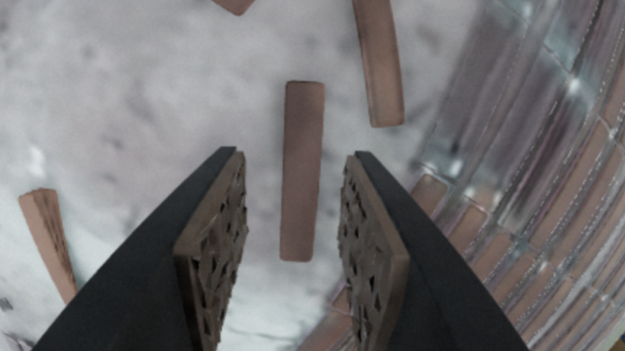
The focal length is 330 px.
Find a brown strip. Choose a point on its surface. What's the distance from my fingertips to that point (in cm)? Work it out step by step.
Where the fingertips would meet: pixel (293, 198), depth ≈ 8.3 cm
Brown strip: pixel (295, 200), depth ≈ 11.1 cm
Ahead = object depth - fingertip depth = 11.1 - 8.3 = 2.8 cm
Right of the fingertips ≈ 0.1 cm
Down from the fingertips ≈ -0.1 cm
Total distance = √(ahead² + right² + down²) = √(2.8² + 0.1² + (-0.1)²) = 2.8 cm
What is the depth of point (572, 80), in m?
0.086
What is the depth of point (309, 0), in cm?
8.5
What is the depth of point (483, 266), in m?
0.120
